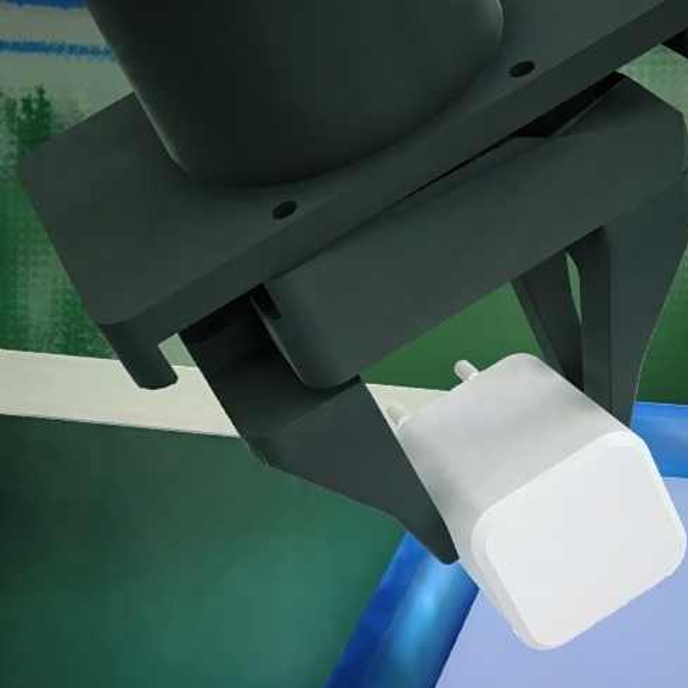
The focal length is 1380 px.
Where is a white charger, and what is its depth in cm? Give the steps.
Pixel: (581, 545)
Edges: (453, 539), (629, 429)
Span in pixels = √((629 − 453)² + (539 − 429)²) = 208 px
True span ≈ 3.8 cm
Depth = focal length × true span / span in pixels = 1380 × 3.8 / 208 = 25.2 cm
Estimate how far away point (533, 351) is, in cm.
54.7
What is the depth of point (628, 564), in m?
0.258
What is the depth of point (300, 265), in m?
0.195
